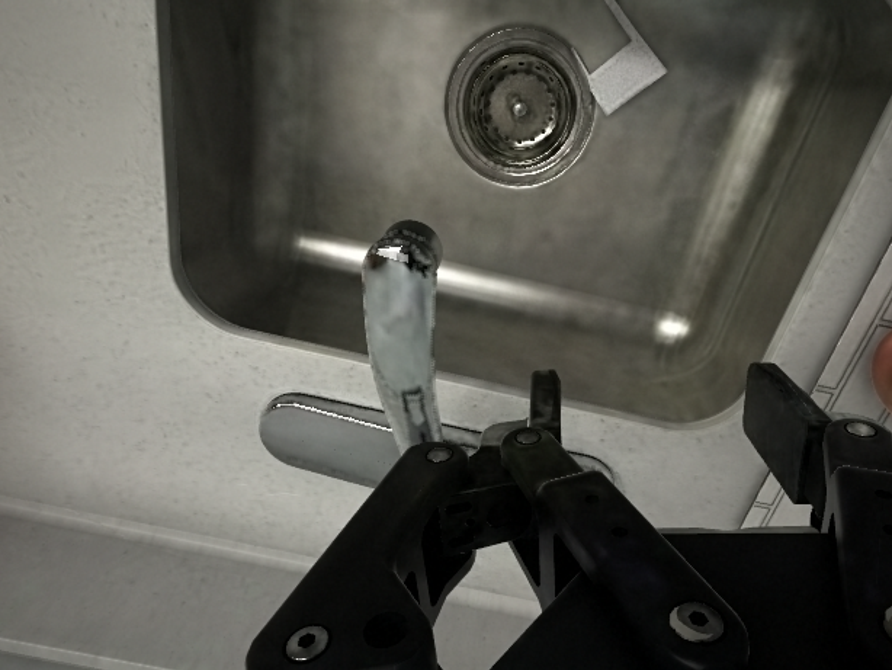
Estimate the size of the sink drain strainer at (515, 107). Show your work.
Real size ≈ 8.1 cm
Opposite edges: (468, 107), (570, 107)
Size in the image = 570 − 468 = 102 px
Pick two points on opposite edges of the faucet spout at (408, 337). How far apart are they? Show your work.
Real size ≈ 2.5 cm
Opposite edges: (366, 337), (434, 337)
Size in the image = 434 − 366 = 68 px
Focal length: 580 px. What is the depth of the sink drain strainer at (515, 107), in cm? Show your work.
Depth = focal length × real size ÷ size in the image = 580 × 8.1 ÷ 102 = 46.1 cm
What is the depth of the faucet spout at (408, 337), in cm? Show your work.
Depth = focal length × real size ÷ size in the image = 580 × 2.5 ÷ 68 = 21.3 cm
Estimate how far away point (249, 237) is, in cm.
47.6
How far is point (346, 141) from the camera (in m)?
0.465
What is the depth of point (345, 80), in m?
0.444
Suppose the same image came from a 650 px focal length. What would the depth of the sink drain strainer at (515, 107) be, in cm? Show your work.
Depth = focal length × real size ÷ size in the image = 650 × 8.1 ÷ 102 = 51.6 cm
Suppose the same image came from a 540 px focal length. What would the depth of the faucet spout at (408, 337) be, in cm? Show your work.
Depth = focal length × real size ÷ size in the image = 540 × 2.5 ÷ 68 = 19.9 cm
